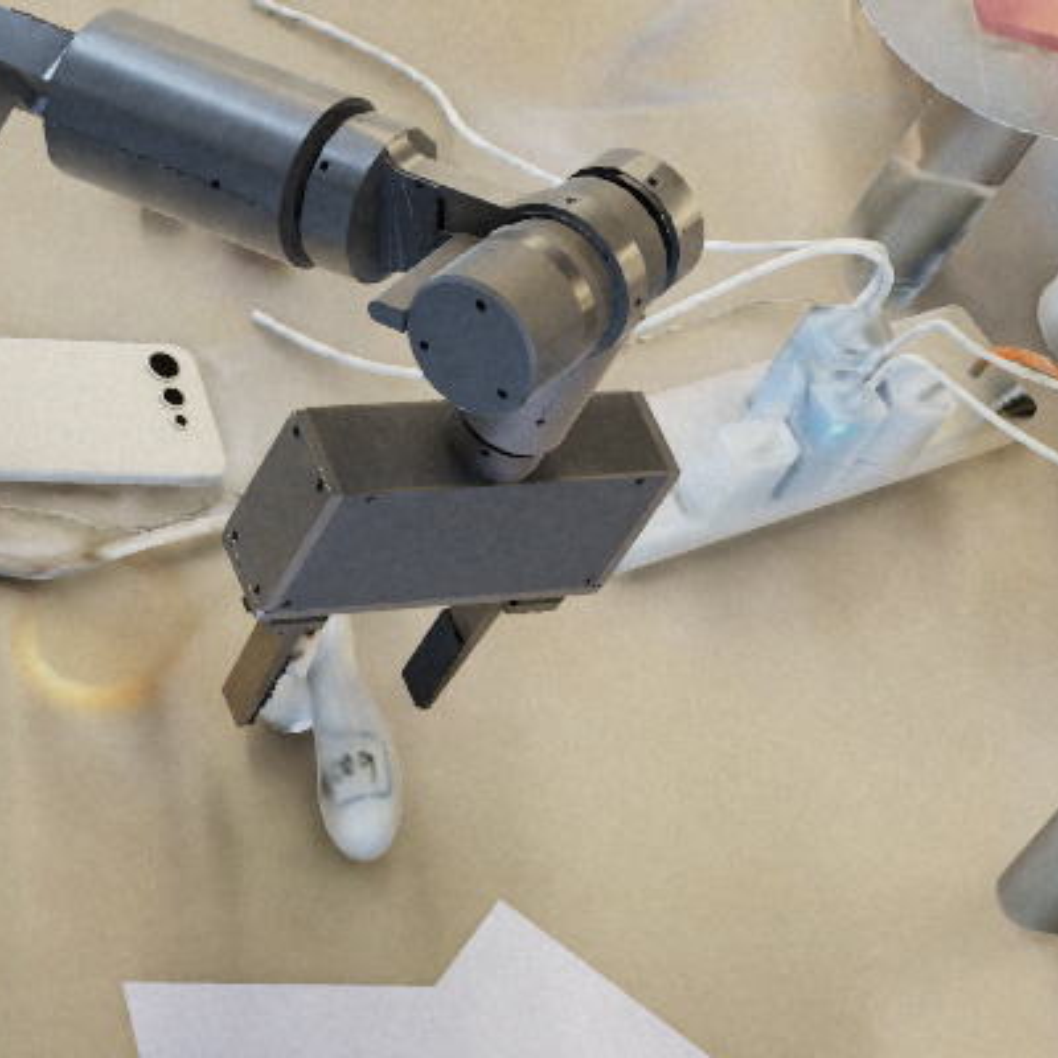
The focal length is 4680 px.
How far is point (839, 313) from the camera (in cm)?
216.4
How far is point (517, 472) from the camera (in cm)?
184.6
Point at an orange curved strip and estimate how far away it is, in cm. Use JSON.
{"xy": [1024, 358], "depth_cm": 219.4}
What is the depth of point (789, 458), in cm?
213.9
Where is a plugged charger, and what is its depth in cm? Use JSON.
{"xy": [829, 424], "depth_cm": 213.8}
